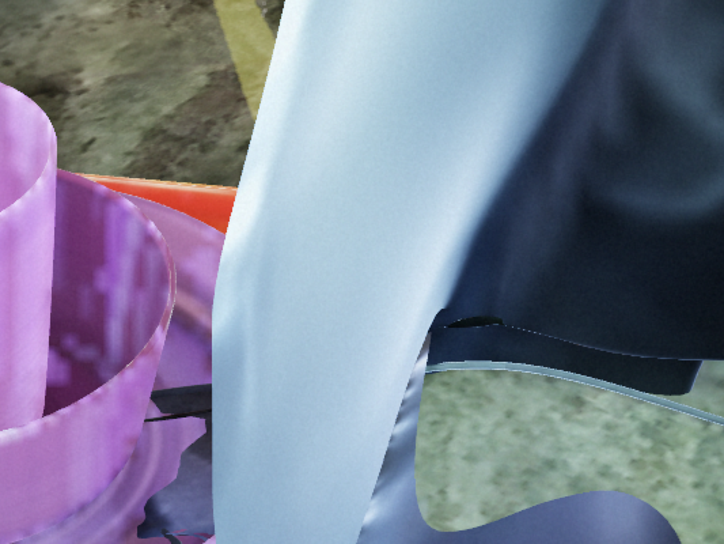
camera-to-surface at column 550, row 283 distance (mm) = 693
lens-to-surface at column 304, row 446 distance (mm) = 591
sensor-to-surface at column 486, row 21 distance (mm) = 592
camera range to the surface at column 177, row 444 (mm) = 697
Euclidean distance the surface at column 304, row 446 to the surface at column 177, row 444 (mm) = 111
